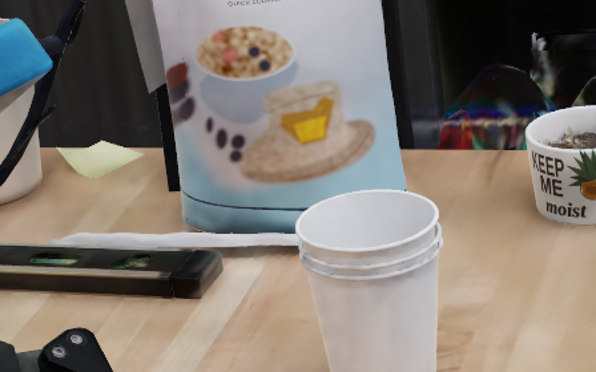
Is the white round container located at (590, 181) set back farther from the camera than the white stacked cups located at (373, 358)? (yes/no) Yes.
Need depth of the sticky note located at (97, 154) from the camera. (in metres) Around 1.49 m.
Quick one: depth of the point at (17, 215)? (in metres) Around 1.40 m.
Checking: how far is the wrapped straw located at (237, 238) from my camera right now? (in metres) Around 1.29 m.
Tell me the distance between the camera and the white cup located at (382, 213). (in metres) Around 1.10 m.
Can you estimate how far the sticky note located at (97, 154) is from the white cup located at (382, 213)? (in metres) Around 0.44 m.
